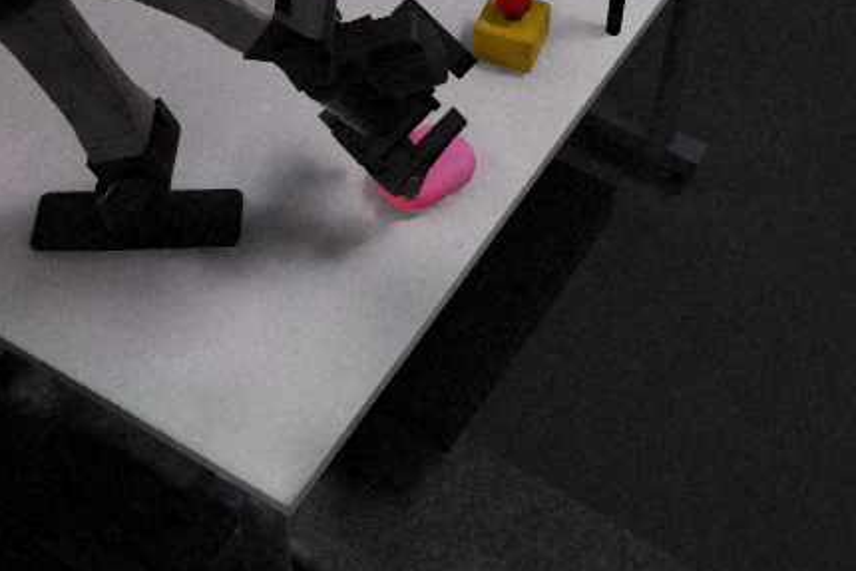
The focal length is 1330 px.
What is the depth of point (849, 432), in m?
2.064
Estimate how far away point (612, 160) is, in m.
2.385
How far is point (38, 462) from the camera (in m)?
1.863
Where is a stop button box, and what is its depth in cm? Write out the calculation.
Pixel: (510, 14)
Edge pixels: (481, 12), (543, 43)
Size in the image = √((543 - 481)² + (43 - 12)²) = 69 px
Physical size ≈ 7.9 cm
Depth = focal length × physical size / size in the image = 1330 × 7.9 / 69 = 152.3 cm
